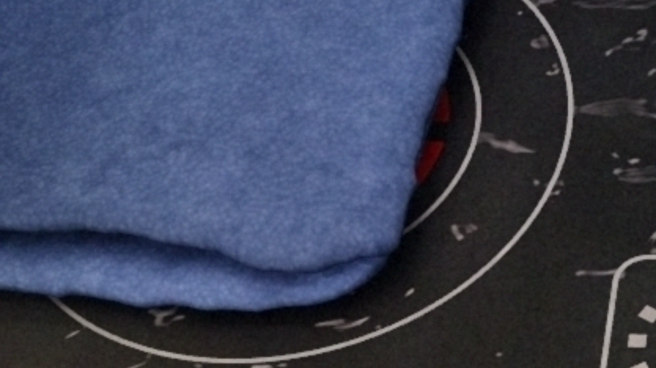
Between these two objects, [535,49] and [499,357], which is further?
[535,49]

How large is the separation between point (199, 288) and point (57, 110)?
0.042 meters

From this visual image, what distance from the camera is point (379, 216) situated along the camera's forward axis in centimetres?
31.8

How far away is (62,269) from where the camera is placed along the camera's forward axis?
13.20 inches

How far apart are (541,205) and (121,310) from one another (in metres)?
0.066

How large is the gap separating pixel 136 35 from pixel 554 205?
0.245 ft

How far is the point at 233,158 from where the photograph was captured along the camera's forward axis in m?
0.329

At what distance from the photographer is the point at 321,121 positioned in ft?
1.082

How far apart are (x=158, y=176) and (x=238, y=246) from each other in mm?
20

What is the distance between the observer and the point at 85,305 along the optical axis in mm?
337

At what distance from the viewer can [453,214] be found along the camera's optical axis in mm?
333

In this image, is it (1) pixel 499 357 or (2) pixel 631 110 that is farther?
(2) pixel 631 110

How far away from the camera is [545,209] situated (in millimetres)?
329

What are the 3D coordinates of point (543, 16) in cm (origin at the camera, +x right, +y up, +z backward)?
(3.5, 2.7, -35.5)

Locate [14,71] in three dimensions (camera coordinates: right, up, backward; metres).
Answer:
(-0.051, 0.018, -0.358)

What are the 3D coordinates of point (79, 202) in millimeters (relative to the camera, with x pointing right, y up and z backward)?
(-37, -3, -330)

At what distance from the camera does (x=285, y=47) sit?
0.341 m

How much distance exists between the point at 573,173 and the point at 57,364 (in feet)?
0.274

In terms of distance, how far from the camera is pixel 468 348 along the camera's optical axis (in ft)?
1.037

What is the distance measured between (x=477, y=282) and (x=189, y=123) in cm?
5.1
